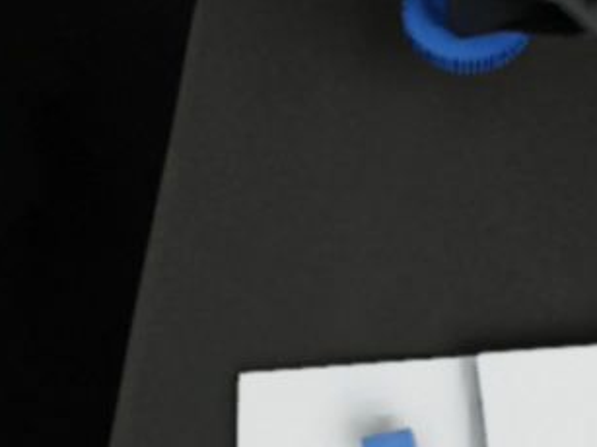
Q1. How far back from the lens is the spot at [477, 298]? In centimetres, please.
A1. 37.3 centimetres

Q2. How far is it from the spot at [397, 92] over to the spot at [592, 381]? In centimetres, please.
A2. 18.1 centimetres

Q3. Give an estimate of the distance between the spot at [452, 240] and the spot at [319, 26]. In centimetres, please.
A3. 15.1 centimetres

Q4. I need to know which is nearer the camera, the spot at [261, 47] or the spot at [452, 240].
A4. The spot at [452, 240]

